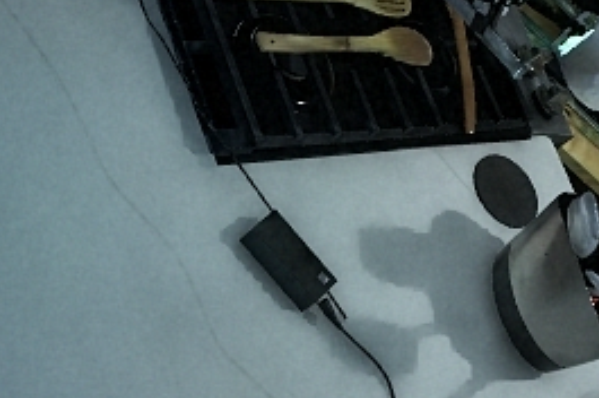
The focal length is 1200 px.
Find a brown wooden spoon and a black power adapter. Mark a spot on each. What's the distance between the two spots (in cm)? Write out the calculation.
Brown wooden spoon: pixel (469, 100), depth ≈ 163.3 cm
Black power adapter: pixel (272, 236), depth ≈ 134.1 cm
Offset in the image plane ≈ 29.5 cm
Depth offset = 163.3 − 134.1 = 29.2 cm
Straight-line distance = √(offset in the image plane² + depth offset²) = √(29.5² + 29.2²) = 41.5 cm
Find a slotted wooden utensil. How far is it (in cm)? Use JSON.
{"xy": [369, 3], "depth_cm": 161.7}
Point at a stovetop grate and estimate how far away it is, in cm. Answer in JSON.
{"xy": [430, 109], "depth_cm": 160.1}
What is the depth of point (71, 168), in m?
1.265
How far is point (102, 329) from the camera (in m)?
1.201
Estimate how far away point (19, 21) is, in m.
1.311
